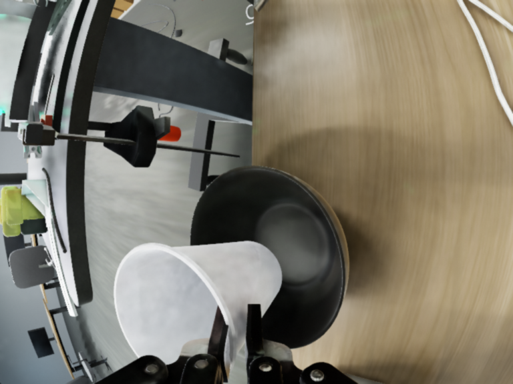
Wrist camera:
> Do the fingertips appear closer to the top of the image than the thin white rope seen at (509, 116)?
Nope
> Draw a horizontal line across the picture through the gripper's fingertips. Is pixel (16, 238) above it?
Yep
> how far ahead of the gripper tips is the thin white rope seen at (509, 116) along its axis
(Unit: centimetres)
3.6 cm
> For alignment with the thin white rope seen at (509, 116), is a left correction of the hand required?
Nope
